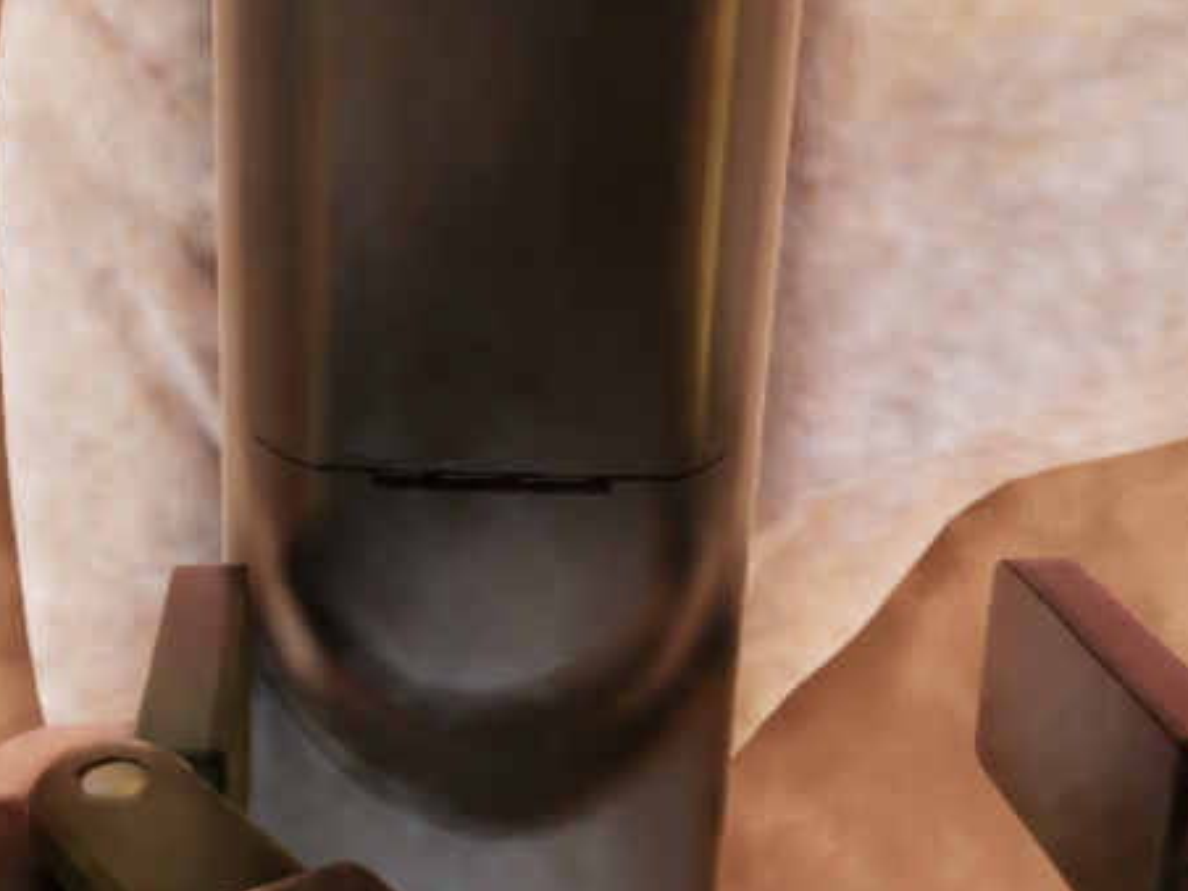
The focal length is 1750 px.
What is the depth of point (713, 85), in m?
0.137
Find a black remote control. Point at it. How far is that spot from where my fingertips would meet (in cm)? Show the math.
Where the fingertips would meet: pixel (605, 625), depth ~ 17.2 cm
Black remote control: pixel (521, 771), depth ~ 16.5 cm
Ahead = object depth - fingertip depth = 16.5 - 17.2 = -0.7 cm
Right of the fingertips ~ -0.9 cm
Down from the fingertips ~ 1.3 cm
Total distance = sqrt(ahead**2 + right**2 + down**2) = sqrt((-0.7)**2 + (-0.9)**2 + 1.3**2) = 1.7 cm
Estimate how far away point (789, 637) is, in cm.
18.9
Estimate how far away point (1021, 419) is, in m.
0.164
